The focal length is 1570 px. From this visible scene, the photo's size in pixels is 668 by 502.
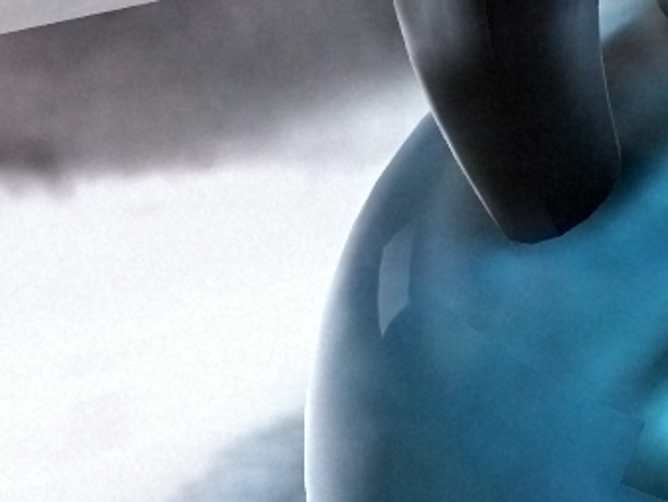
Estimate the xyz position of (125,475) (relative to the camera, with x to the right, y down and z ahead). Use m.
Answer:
(-0.044, 0.048, 0.330)

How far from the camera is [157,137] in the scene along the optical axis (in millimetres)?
341

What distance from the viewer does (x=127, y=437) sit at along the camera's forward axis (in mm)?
341

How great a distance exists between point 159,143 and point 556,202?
0.582 feet

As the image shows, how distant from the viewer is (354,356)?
20.3 cm

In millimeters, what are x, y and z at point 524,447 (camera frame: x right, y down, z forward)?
(21, 21, 170)

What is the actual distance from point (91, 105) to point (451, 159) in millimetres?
142

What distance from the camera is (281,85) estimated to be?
1.152ft

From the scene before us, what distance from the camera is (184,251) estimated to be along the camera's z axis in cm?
35.4

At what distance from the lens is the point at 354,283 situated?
21.3cm

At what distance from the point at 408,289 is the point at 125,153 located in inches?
6.10

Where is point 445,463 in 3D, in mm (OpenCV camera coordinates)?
(13, 24, 179)

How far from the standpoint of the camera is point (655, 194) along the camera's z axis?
175mm

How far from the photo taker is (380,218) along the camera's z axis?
0.22m

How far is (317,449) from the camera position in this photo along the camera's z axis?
0.699 ft
